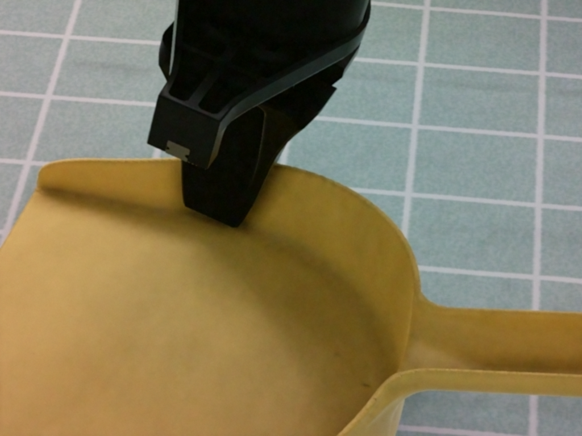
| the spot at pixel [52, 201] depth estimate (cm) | 75 |
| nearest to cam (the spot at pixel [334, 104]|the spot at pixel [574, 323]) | spot at pixel [574, 323] |
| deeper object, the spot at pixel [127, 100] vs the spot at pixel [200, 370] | spot at pixel [127, 100] |
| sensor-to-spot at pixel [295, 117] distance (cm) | 67 |
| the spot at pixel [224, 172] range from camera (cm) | 71 |
